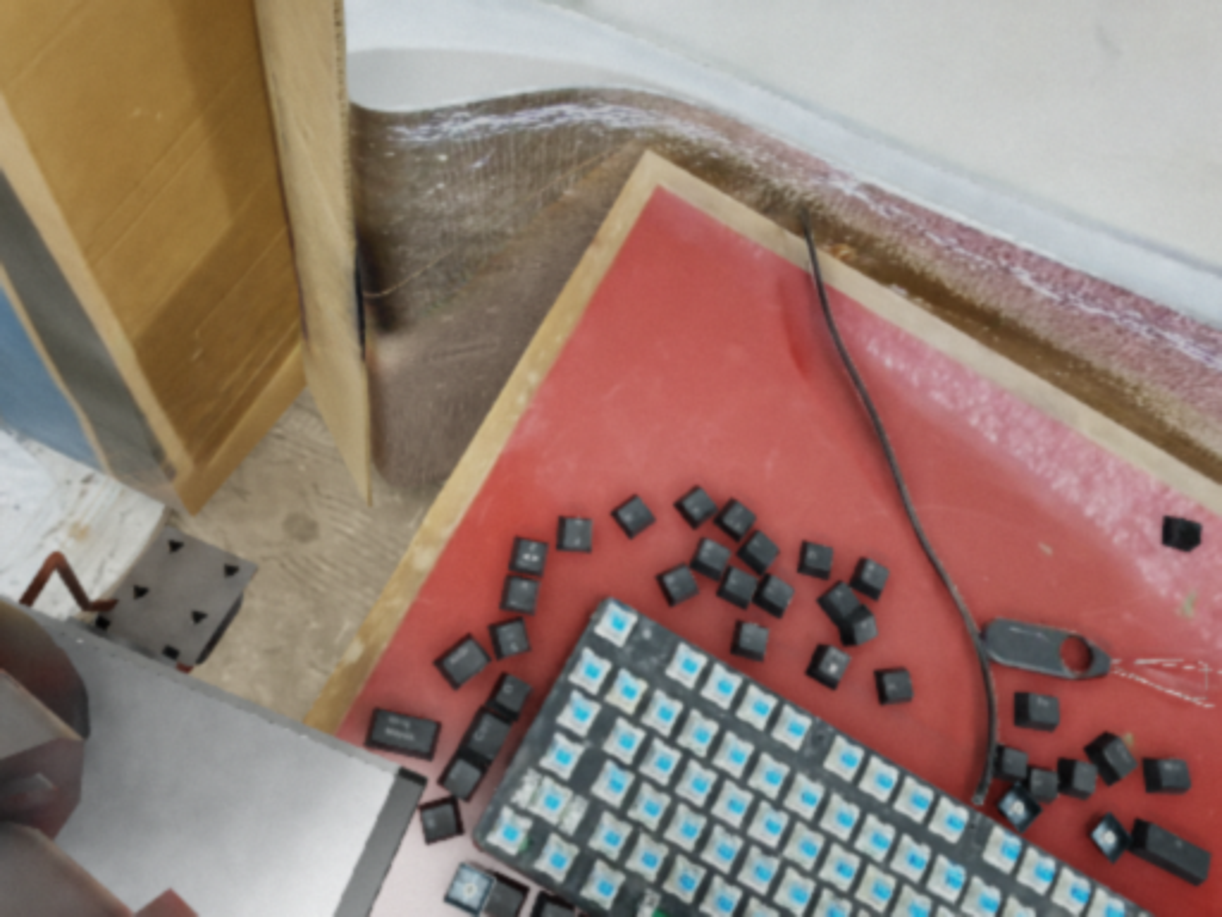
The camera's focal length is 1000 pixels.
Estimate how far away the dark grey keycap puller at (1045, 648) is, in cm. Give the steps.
Actual size ≈ 2.7 cm
Endpoints: (1040, 675), (1050, 625)
Size in pixels = √((1050 - 1040)² + (675 - 625)²) = 51 px
Distance = focal length · actual size / size in pixels = 1000 · 2.7 / 51 = 52.9 cm
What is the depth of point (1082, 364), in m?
0.581
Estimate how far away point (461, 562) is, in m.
0.486
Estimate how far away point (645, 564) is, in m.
0.503
